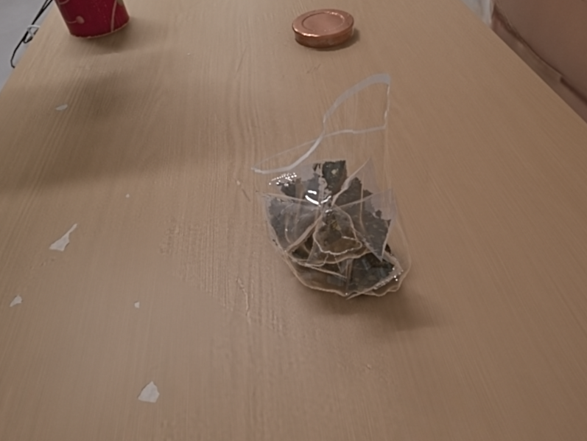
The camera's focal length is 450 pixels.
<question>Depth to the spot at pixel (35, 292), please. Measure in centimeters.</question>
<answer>Approx. 39.0 centimeters.</answer>
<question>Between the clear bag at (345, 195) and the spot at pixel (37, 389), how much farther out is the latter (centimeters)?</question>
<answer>Approx. 8.1 centimeters.</answer>
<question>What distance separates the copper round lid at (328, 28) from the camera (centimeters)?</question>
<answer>Approx. 63.0 centimeters.</answer>
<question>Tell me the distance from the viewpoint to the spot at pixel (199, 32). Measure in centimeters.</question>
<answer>Approx. 70.8 centimeters.</answer>
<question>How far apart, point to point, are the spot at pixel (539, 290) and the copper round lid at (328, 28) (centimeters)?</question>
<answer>Approx. 46.1 centimeters.</answer>
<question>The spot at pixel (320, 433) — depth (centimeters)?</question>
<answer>Approx. 28.7 centimeters.</answer>
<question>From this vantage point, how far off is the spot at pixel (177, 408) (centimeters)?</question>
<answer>Approx. 30.9 centimeters.</answer>
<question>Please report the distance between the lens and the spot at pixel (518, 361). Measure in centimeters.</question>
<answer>Approx. 30.2 centimeters.</answer>
